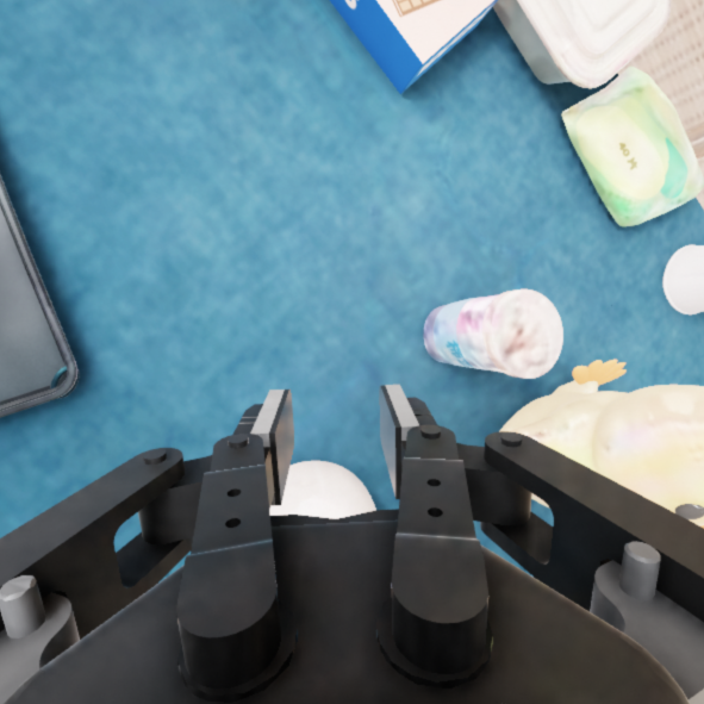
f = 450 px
If I'm looking through this camera, how far away is the surface at <659, 492>? Roughly is fine. Write numbers in words.

twenty-seven centimetres

How much distance separates the camera from the surface at <671, 593>? Roughly is fine. Write numbers in words.

seven centimetres

depth of the green tissue pack seen at <614, 139>
Roughly is fine. Write numbers in words.

thirty-nine centimetres

Find the depth of the surface at <70, 596>. Roughly is fine. Write numbers in words.

eight centimetres

Find the depth of the surface at <169, 698>. Roughly is fine. Write numbers in words.

five centimetres

Which one is deeper in the image, the surface at <658, 540> or the surface at <394, 410>?

the surface at <394, 410>

